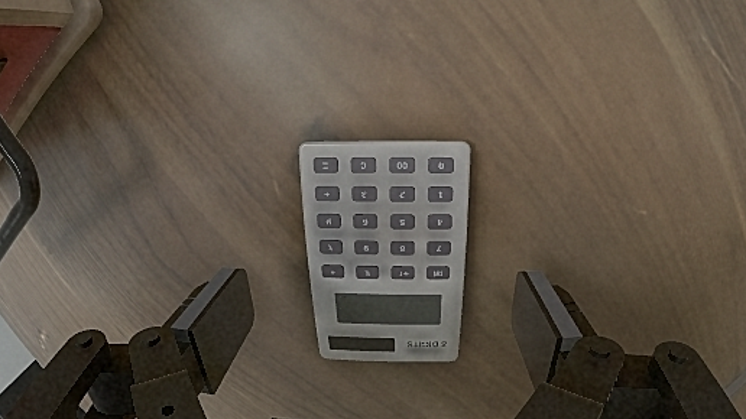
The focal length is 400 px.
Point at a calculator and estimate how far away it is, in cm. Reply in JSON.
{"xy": [406, 244], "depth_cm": 12.9}
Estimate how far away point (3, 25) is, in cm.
7.6
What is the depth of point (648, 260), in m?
0.14
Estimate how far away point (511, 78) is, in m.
0.12
